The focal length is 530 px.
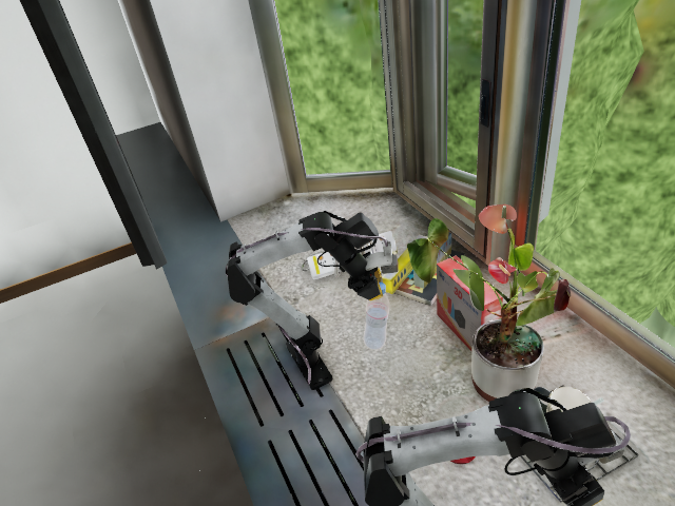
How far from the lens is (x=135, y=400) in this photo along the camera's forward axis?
2.528 m

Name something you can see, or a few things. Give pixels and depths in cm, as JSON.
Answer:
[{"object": "clear water bottle", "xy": [374, 339], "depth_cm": 144.0}, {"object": "potted plant", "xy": [506, 368], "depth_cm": 125.8}]

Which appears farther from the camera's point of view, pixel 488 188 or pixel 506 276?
pixel 488 188

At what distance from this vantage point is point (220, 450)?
225.8cm

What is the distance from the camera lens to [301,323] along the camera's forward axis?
1.418 m

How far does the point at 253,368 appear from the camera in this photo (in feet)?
5.102

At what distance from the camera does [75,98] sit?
1.519m

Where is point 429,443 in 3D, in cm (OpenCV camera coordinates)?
(13.9, 28.6, 79.0)

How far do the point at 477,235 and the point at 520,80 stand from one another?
51.5 centimetres

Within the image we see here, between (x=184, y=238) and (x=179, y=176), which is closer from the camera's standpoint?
(x=184, y=238)

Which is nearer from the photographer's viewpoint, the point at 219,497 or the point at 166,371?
the point at 219,497

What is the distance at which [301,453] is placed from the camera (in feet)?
4.903

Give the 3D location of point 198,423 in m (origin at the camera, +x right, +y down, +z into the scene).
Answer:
(-0.628, 0.771, 2.380)

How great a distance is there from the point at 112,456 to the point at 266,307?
1.441 m

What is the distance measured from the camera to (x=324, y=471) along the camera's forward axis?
4.185 ft

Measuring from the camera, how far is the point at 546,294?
1146 millimetres

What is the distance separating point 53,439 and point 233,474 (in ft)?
2.992

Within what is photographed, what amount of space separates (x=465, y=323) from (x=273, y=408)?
581 millimetres
